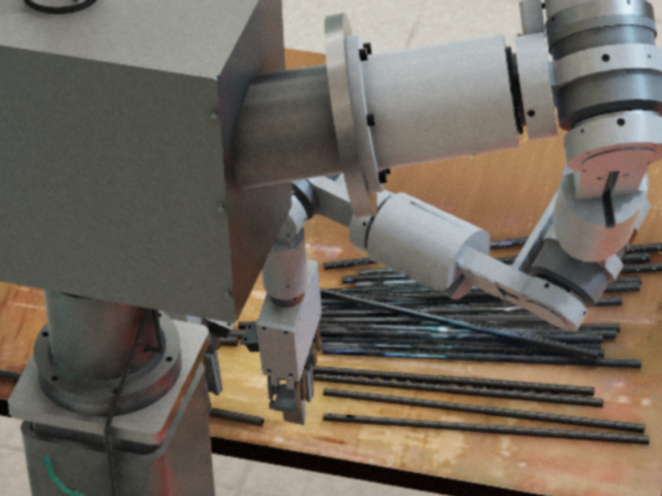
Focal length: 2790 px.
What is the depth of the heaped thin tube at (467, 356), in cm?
311.4
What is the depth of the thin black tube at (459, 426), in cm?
302.9
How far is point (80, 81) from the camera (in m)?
2.21
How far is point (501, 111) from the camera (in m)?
2.22
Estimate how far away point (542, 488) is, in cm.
297.7
